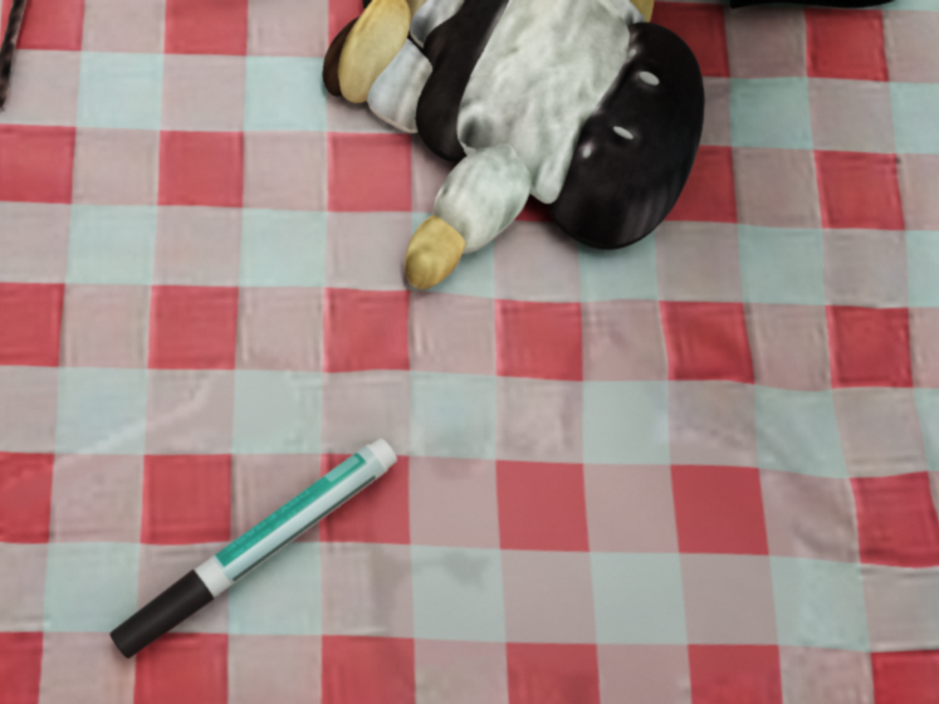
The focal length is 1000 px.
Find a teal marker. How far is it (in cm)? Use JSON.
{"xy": [321, 503], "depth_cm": 43.5}
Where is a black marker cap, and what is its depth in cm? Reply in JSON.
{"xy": [131, 632], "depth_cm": 42.0}
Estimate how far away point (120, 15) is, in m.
0.498
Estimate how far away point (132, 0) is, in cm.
50.0
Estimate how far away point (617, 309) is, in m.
0.475
